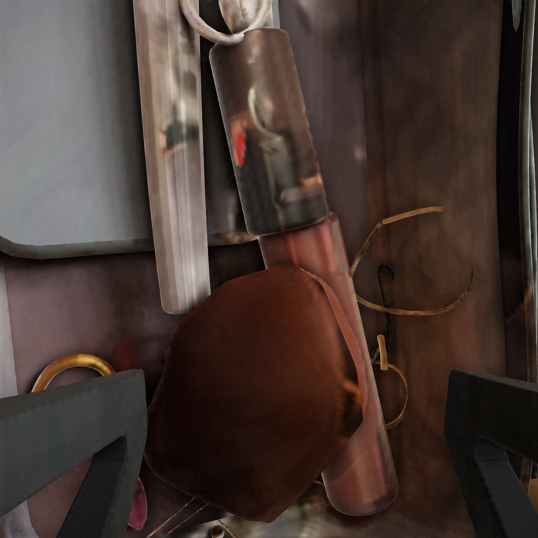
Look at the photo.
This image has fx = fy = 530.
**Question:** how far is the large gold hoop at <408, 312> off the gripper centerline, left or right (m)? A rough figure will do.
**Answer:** It comes to 0.03 m right.

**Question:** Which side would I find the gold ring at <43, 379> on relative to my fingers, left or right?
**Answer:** Pretty sure it's left.

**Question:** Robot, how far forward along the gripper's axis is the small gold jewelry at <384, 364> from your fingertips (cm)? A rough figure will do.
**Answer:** 3 cm along the approach axis.

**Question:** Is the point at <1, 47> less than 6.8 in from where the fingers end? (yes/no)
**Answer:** Yes.

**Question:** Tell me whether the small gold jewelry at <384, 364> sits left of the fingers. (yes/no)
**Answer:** No.

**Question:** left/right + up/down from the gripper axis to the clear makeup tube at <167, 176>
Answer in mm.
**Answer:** Move 26 mm left and 43 mm up.

